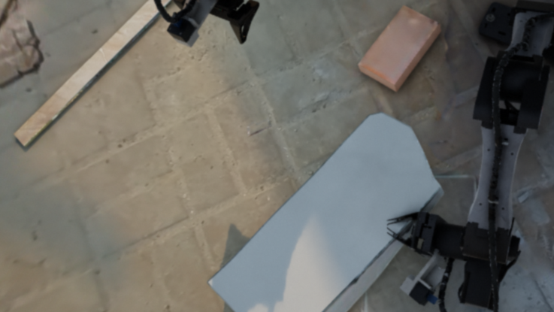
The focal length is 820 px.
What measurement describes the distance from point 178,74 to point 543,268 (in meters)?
0.814

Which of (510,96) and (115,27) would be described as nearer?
(510,96)

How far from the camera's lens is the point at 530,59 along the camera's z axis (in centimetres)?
121.8

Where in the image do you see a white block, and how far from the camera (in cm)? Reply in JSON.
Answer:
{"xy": [327, 235], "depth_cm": 141.8}

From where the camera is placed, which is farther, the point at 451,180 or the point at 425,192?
the point at 451,180

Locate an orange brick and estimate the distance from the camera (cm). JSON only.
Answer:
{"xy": [396, 46], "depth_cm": 154.2}

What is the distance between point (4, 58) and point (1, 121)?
15.1 cm

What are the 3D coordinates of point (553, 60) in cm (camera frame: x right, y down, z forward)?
(50.6, -17.5, 149.3)

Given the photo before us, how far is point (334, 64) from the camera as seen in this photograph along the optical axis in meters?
1.621

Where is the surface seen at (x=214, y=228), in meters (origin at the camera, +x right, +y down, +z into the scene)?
(-0.121, 0.141, 1.582)

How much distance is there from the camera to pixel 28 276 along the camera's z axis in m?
1.652

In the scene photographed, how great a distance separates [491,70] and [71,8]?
101.3 centimetres

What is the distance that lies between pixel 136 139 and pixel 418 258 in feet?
2.045

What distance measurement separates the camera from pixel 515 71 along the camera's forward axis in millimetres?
1178

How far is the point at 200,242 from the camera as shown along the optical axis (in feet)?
5.188

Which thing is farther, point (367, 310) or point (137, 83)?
point (137, 83)

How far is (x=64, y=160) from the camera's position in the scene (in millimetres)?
1711

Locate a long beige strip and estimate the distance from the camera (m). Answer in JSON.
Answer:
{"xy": [116, 48], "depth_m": 1.748}

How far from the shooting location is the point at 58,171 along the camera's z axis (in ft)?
5.600

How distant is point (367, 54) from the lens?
61.09 inches
